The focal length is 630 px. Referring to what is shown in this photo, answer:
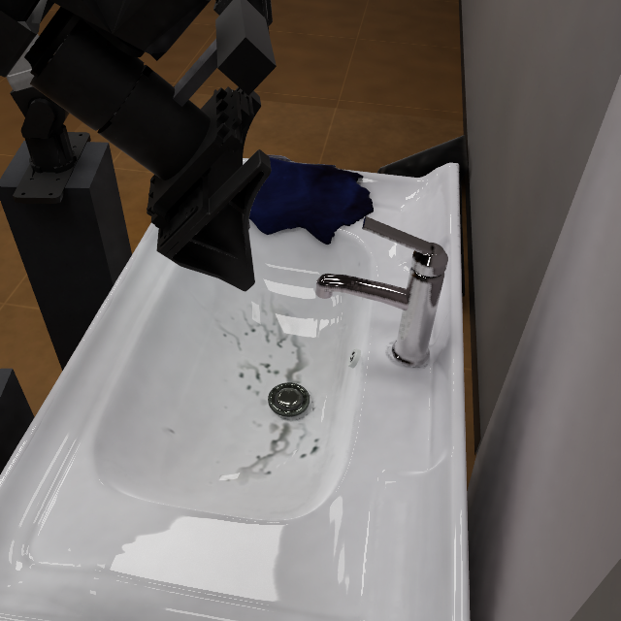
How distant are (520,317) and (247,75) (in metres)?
1.03

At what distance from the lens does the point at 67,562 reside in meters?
0.57

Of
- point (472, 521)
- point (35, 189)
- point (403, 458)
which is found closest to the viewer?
point (403, 458)

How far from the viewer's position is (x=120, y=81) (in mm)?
397

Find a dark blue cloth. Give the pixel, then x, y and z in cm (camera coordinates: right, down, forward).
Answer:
[321,198], at (1.8, -17.8, 99.7)

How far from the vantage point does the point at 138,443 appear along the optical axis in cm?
73.3

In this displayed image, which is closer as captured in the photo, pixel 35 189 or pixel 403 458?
pixel 403 458

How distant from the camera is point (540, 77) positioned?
4.572 feet

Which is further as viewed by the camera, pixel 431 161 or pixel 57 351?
pixel 431 161

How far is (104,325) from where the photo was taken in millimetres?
766

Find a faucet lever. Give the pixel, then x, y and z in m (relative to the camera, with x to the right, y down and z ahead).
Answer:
(431, 262), at (0.127, -0.050, 0.658)

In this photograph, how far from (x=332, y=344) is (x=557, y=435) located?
1.571 ft

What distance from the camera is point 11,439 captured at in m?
0.69

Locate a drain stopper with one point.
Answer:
(282, 397)

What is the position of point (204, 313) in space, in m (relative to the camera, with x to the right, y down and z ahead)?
(-0.155, 0.005, 0.919)

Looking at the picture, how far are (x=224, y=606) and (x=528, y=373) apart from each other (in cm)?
53.5

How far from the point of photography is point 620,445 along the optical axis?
1.007 ft

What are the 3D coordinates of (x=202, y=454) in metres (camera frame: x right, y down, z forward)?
(-0.136, 0.181, 0.788)

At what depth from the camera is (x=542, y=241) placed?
46.77 inches

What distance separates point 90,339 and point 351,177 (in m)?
0.49
